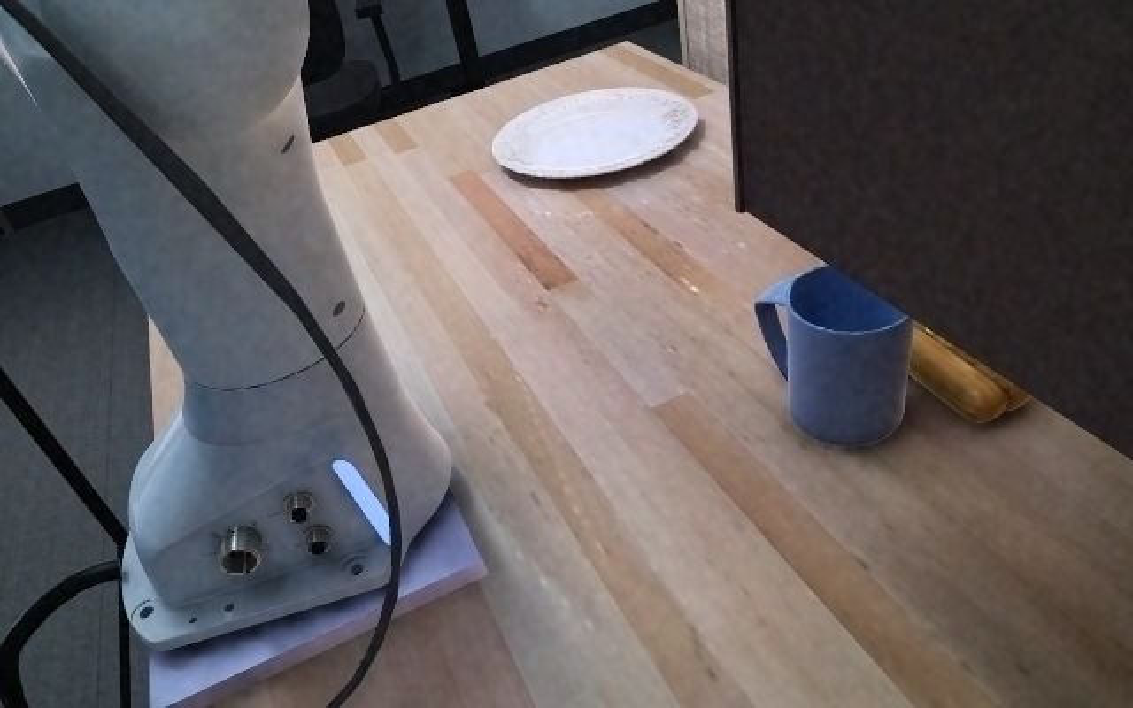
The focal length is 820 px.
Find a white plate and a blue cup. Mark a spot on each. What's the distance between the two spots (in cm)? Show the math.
White plate: pixel (609, 128), depth ≈ 103.7 cm
Blue cup: pixel (831, 402), depth ≈ 53.2 cm
Gap across the image ≈ 33.9 cm
Depth gap = 103.7 − 53.2 = 50.5 cm
Straight-line distance = √(gap across the image² + depth gap²) = √(33.9² + 50.5²) = 60.8 cm
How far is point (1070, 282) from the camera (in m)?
0.199
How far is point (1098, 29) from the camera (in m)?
0.169
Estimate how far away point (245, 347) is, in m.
0.425
